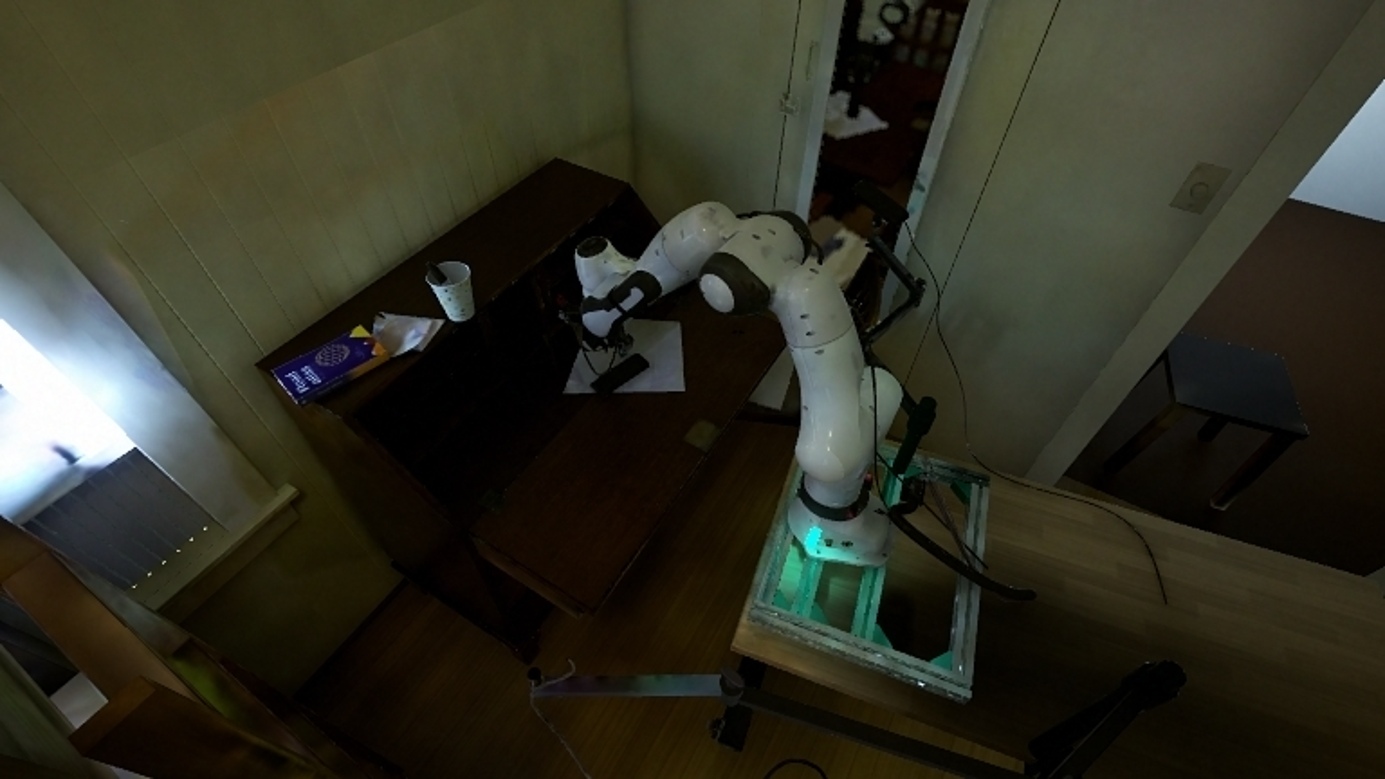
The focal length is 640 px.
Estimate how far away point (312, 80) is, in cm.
124.3
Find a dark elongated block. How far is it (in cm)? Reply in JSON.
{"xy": [603, 386], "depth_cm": 163.5}
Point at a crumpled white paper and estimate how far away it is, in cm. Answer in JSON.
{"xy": [392, 334], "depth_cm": 140.2}
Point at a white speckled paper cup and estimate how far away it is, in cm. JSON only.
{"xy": [458, 302], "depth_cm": 139.6}
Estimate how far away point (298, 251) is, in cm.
135.8
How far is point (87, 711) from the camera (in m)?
1.13
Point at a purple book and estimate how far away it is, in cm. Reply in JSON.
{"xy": [354, 348], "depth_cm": 134.0}
